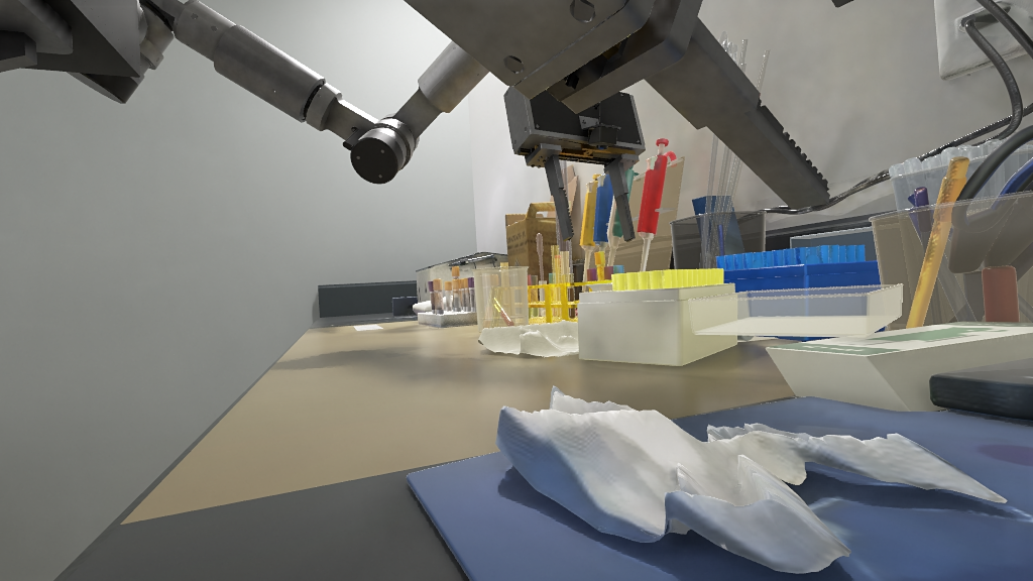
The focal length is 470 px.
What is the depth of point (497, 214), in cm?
172.0
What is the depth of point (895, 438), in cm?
12.5
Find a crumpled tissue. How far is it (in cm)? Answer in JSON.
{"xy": [634, 460], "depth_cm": 12.4}
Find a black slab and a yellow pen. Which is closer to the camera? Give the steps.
Black slab: pixel (1005, 387), depth ≈ 16.8 cm
Yellow pen: pixel (955, 186), depth ≈ 29.3 cm
Compare the depths: 16.8 < 29.3
Answer: black slab
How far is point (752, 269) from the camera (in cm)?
46.3
